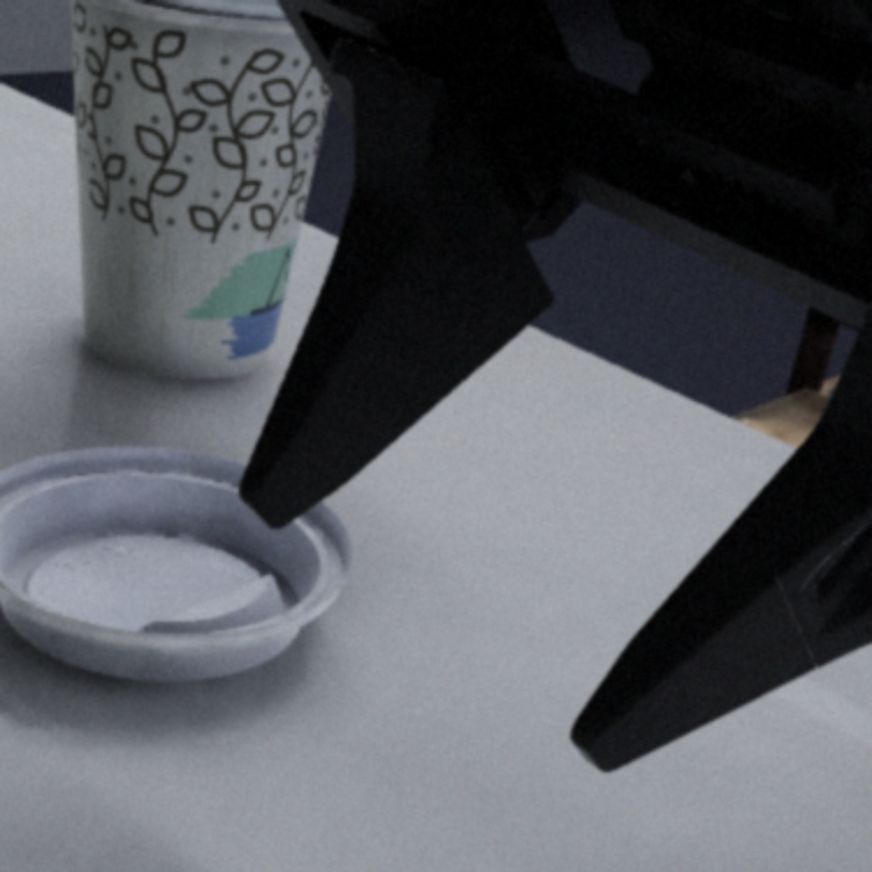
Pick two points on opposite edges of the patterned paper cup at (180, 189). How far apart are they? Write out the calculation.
Physical size ~ 6.9 cm
Endpoints: (78, 189), (308, 189)
Size in pixels = 308 - 78 = 230 px
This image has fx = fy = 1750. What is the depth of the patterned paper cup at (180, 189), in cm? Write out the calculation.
Depth = focal length * physical size / size in pixels = 1750 * 6.9 / 230 = 52.5 cm
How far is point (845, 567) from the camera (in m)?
0.244
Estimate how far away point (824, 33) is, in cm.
25.3
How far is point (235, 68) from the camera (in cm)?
49.2
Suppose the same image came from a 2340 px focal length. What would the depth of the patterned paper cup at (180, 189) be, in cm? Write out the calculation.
Depth = focal length * physical size / size in pixels = 2340 * 6.9 / 230 = 70.2 cm
